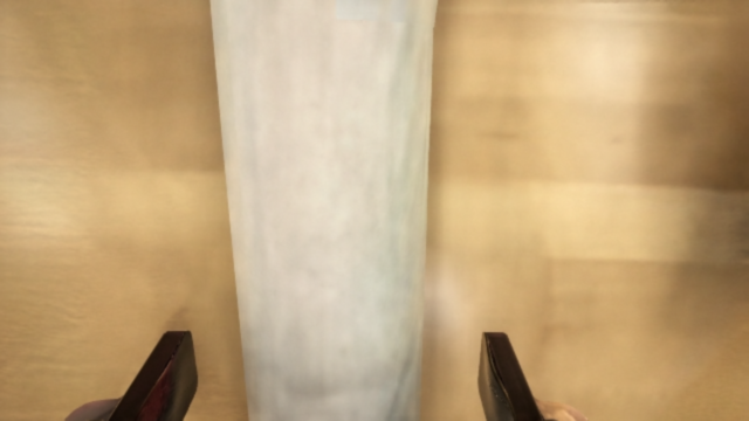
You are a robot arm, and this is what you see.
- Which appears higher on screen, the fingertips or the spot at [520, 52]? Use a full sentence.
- The spot at [520, 52] is higher in the picture.
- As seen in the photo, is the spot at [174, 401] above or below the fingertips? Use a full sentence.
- The spot at [174, 401] appears below the fingertips in the photo.
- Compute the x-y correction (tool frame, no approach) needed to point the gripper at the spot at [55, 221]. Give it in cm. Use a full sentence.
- In the plane perpendicular to the gripper's axis, the tool must move to align with the spot at [55, 221] by 9.7 cm left and 3.0 cm up.
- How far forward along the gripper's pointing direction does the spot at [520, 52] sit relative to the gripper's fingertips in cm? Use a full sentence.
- The along-axis distance from the fingertips to the spot at [520, 52] works out to 2.2 cm.
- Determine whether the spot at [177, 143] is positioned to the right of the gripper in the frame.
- no
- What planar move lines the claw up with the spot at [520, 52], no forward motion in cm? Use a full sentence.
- The in-plane displacement between the gripper axis and the spot at [520, 52] amounts to 5.6 cm right and 8.5 cm up.
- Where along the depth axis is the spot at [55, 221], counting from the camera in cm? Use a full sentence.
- The spot at [55, 221] appears at a camera distance of 17.1 cm.
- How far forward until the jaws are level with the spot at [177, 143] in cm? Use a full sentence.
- The remaining forward travel before the fingers are even with the spot at [177, 143] is 2.1 cm.
